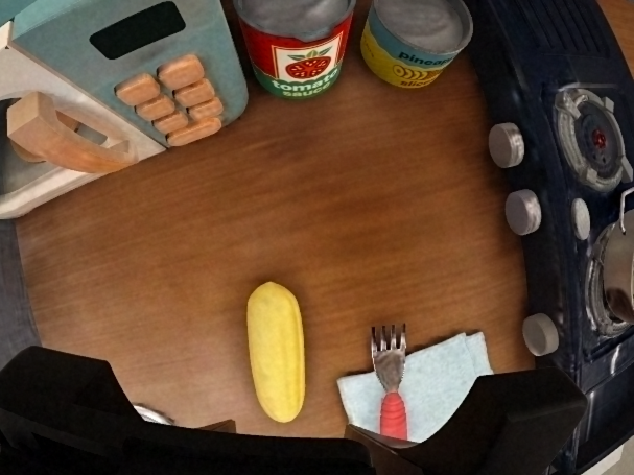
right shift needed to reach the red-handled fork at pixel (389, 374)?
Yep.
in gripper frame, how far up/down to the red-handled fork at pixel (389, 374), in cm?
Down 2.4 centimeters.
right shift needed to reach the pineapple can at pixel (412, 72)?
Yep.
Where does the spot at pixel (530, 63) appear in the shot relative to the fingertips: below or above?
Above.
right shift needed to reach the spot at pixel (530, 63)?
Yep.
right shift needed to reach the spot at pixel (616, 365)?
Yep.
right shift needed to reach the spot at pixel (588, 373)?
Yep.
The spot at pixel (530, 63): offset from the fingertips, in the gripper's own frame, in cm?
Right 15.6 centimeters, then up 18.6 centimeters, then forward 9.4 centimeters.
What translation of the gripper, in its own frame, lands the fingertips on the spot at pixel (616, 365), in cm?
Right 25.3 centimeters, then down 1.8 centimeters, then forward 3.0 centimeters.
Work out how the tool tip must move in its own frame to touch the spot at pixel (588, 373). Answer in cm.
Right 21.4 centimeters, then down 1.7 centimeters, then forward 3.0 centimeters.
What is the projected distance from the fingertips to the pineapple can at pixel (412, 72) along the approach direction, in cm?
11.1 centimeters.
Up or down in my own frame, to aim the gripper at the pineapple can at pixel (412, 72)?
Up.
